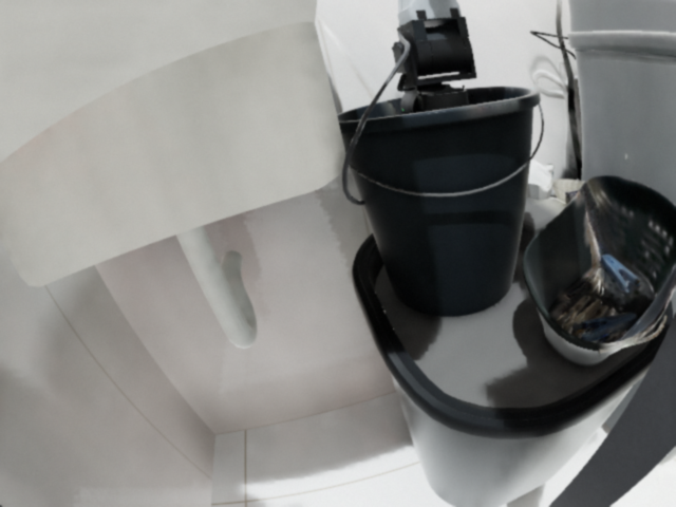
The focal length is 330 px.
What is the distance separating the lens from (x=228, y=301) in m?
0.465

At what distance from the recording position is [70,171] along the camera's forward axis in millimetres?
244

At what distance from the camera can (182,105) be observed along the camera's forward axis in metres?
0.245

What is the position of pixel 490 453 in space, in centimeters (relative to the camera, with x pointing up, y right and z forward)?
(-23.4, 17.9, 31.2)

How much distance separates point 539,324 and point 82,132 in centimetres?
53.8

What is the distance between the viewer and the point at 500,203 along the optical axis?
31.0 cm

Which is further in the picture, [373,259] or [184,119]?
[373,259]

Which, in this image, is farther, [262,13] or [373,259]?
[373,259]

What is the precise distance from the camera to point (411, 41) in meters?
0.300

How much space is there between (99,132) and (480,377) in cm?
45.0

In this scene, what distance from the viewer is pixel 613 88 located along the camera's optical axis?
0.349 metres

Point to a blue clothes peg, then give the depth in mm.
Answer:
[617, 270], 347 mm

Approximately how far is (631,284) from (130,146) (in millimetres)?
607

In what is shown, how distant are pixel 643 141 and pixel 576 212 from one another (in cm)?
20.0

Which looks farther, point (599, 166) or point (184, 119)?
point (599, 166)

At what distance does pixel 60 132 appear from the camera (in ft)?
0.739

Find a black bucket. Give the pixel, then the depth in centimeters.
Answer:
[451,164], 28.3 centimeters

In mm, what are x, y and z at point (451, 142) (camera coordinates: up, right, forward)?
(98, 100, 270)

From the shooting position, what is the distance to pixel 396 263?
0.400m
